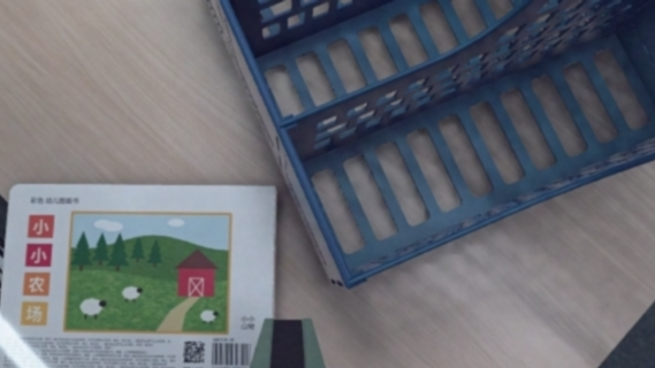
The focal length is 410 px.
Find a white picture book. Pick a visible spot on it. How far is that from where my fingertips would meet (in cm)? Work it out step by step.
Where the fingertips would meet: pixel (288, 341), depth ≈ 19.8 cm
White picture book: pixel (127, 253), depth ≈ 26.7 cm
Forward = object depth - fingertip depth = 26.7 - 19.8 = 6.9 cm
Right of the fingertips ≈ -10.6 cm
Down from the fingertips ≈ -3.9 cm
Total distance = √(forward² + right² + down²) = √(6.9² + (-10.6)² + (-3.9)²) = 13.2 cm
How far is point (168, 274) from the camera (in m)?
0.27
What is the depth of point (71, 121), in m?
0.29
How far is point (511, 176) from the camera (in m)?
0.28
